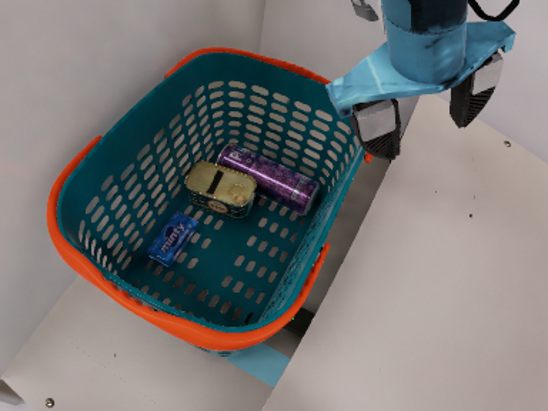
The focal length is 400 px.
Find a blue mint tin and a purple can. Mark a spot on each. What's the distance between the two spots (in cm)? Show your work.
Blue mint tin: at (169, 237), depth ~ 55.6 cm
Purple can: at (286, 196), depth ~ 57.7 cm
Difference across the image ~ 17.8 cm
Depth difference = 57.7 - 55.6 = 2.1 cm
Total distance = sqrt(difference across the image**2 + depth difference**2) = sqrt(17.8**2 + 2.1**2) = 17.9 cm
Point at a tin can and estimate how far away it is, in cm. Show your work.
Position in the image: (236, 190)
Edges: (185, 179), (252, 201)
Apparent size = sqrt((252 - 185)**2 + (201 - 179)**2) = 71 px
True size ~ 10.4 cm
Distance = focal length * true size / apparent size = 400 * 10.4 / 71 = 58.6 cm
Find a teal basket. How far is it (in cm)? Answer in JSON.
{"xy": [64, 231], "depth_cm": 35.1}
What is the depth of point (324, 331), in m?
0.375
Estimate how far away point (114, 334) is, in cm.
50.0
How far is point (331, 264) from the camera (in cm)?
57.9
